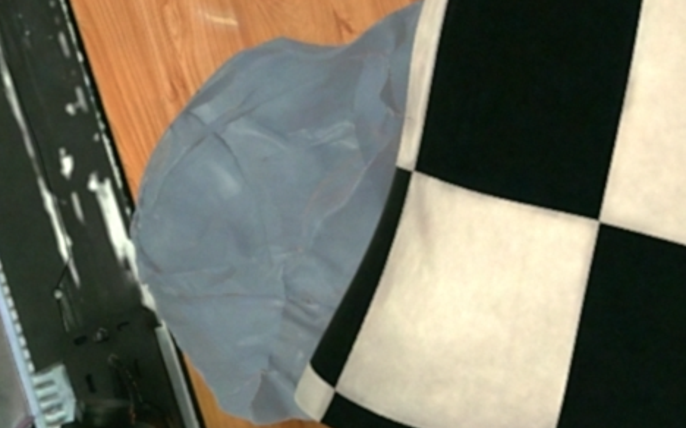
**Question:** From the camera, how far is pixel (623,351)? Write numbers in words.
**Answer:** five hundred seventy-six millimetres

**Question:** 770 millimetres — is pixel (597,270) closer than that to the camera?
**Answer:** yes

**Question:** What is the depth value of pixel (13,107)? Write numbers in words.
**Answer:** eight hundred ninety millimetres

